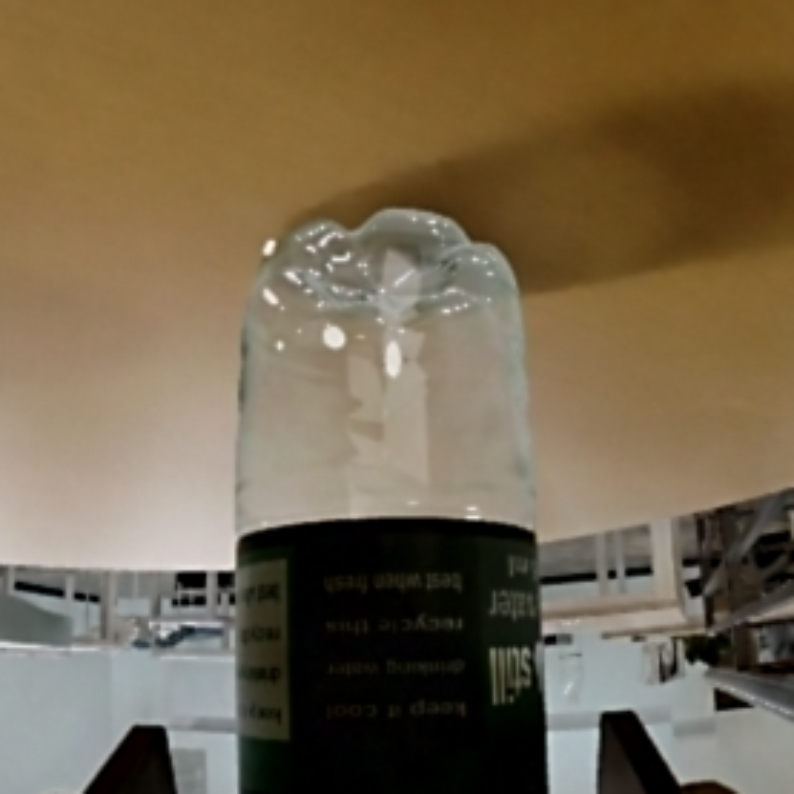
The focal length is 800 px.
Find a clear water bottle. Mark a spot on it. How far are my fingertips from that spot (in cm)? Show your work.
Where the fingertips would meet: pixel (384, 741), depth ~ 15.6 cm
Clear water bottle: pixel (382, 451), depth ~ 13.8 cm
Ahead = object depth - fingertip depth = 13.8 - 15.6 = -1.8 cm
Right of the fingertips ~ 0.1 cm
Down from the fingertips ~ -6.0 cm
Total distance = sqrt(ahead**2 + right**2 + down**2) = sqrt((-1.8)**2 + 0.1**2 + (-6.0)**2) = 6.3 cm
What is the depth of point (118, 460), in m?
0.34
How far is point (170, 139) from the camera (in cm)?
13.3
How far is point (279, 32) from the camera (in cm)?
11.1
